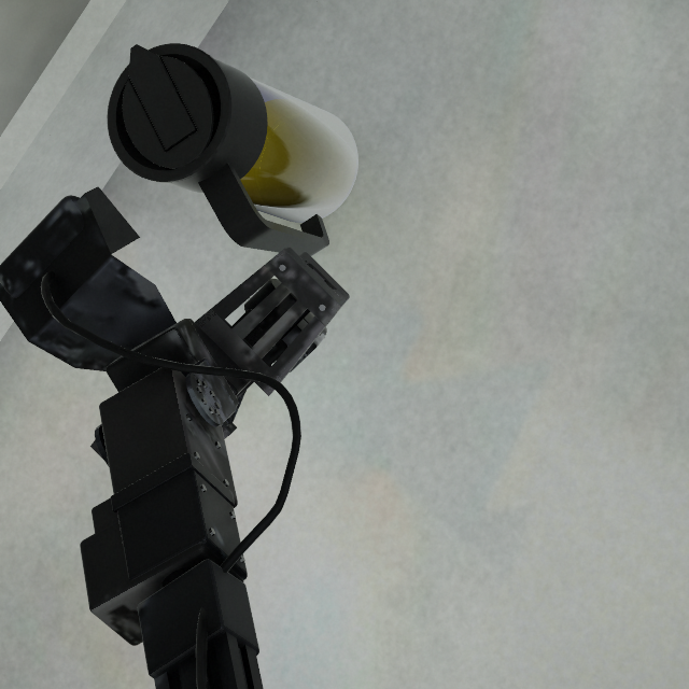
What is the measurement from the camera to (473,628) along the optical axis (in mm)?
1494

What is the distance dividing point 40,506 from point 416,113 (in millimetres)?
337

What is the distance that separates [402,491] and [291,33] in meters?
0.285

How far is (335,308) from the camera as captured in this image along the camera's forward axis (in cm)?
130.5

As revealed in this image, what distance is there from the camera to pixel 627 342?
147.3 centimetres

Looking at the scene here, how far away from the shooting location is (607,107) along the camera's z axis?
1492mm

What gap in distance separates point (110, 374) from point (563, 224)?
350mm

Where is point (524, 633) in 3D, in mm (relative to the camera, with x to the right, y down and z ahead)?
(102, 163, 1481)

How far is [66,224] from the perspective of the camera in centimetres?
126.7

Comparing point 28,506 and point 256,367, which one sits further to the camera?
point 28,506

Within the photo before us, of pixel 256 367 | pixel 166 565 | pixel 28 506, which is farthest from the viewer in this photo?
pixel 28 506

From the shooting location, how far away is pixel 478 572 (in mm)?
1496

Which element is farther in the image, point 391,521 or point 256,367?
point 391,521

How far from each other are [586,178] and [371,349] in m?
0.161

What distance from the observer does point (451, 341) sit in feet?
4.975

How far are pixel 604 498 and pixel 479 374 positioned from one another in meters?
0.104

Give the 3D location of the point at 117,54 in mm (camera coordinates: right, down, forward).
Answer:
(-133, -170, 1539)

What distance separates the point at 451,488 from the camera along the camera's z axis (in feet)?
4.946

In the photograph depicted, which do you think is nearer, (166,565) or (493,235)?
(166,565)

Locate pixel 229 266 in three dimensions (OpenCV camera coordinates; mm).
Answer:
(-69, -47, 1580)

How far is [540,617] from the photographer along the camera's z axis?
147.8 centimetres

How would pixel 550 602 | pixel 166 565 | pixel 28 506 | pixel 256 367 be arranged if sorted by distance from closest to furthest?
pixel 166 565, pixel 256 367, pixel 550 602, pixel 28 506

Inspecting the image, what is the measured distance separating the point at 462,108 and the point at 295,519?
0.260m
